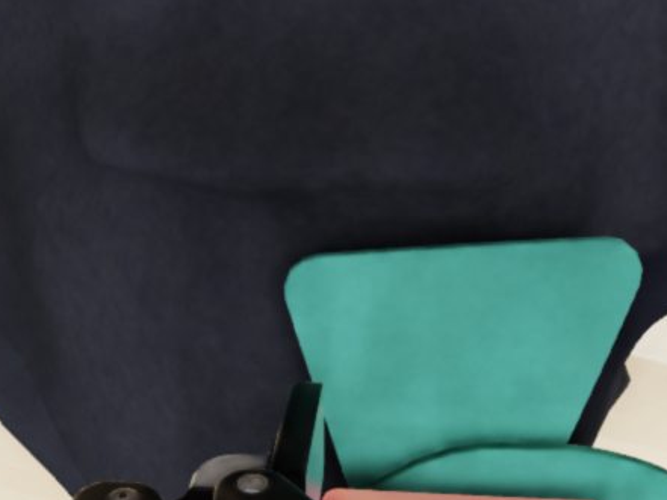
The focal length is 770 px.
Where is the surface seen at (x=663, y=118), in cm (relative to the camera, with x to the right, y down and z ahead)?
(8.1, -3.4, 17.8)

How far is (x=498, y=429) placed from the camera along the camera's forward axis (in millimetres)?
170

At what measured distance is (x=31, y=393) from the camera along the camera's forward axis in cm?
33.3

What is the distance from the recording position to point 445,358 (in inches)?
6.57

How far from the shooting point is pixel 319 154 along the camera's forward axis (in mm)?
148

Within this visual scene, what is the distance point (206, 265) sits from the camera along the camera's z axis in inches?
6.96

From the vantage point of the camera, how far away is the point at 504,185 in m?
0.155

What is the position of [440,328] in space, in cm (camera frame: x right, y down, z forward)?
(2.3, 1.7, 16.5)

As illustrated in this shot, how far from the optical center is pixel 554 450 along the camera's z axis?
0.548 ft

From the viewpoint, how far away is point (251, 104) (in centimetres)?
15.4

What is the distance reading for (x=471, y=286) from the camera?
0.532ft

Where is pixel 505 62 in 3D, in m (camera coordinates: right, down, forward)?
(0.035, -0.039, 0.154)
